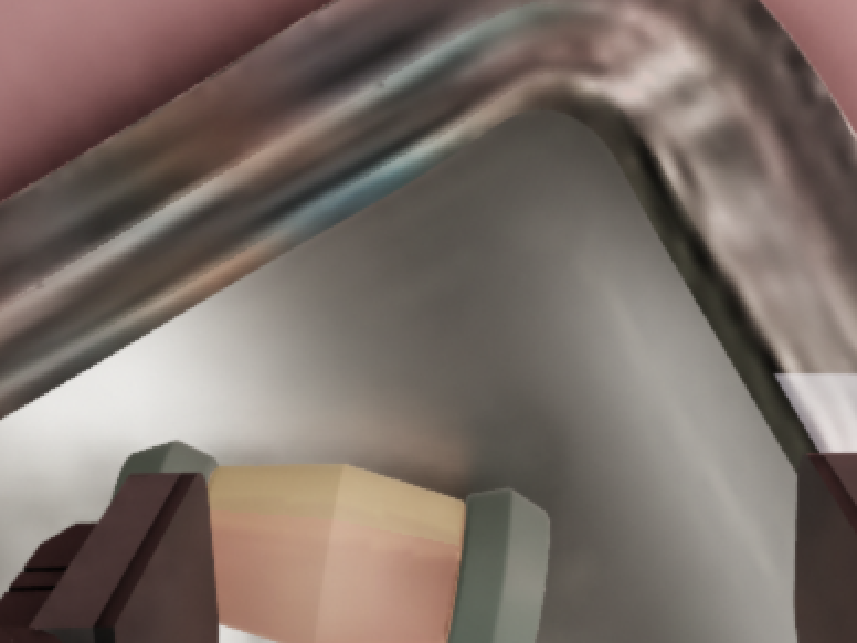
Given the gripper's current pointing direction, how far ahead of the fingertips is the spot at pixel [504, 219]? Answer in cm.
8 cm
